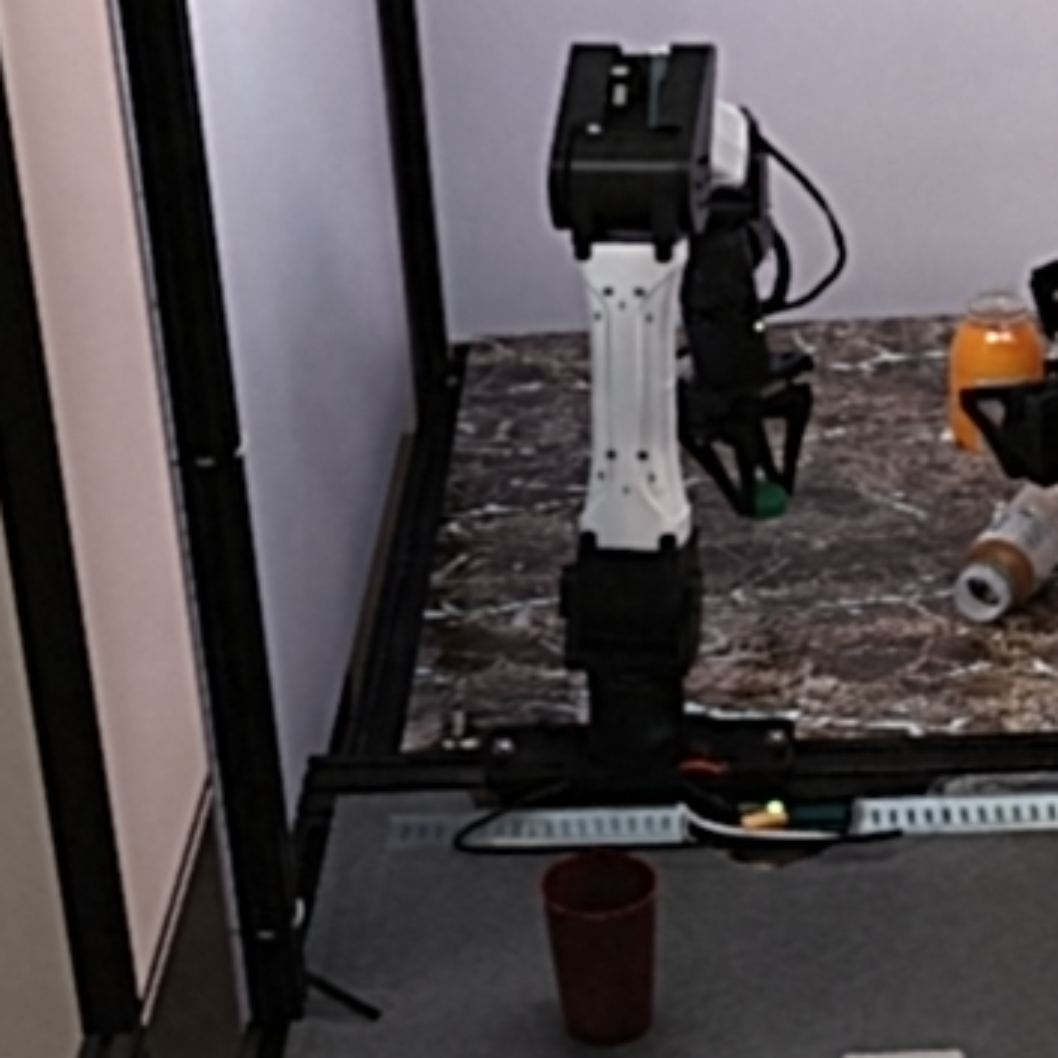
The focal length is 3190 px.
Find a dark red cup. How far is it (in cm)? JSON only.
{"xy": [599, 984], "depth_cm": 178.2}
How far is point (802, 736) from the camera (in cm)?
210.8
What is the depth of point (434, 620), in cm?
229.6
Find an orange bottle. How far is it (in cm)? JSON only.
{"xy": [999, 318], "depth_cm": 216.7}
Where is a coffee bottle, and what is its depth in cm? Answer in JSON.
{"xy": [1044, 542], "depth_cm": 224.5}
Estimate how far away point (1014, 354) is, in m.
2.170
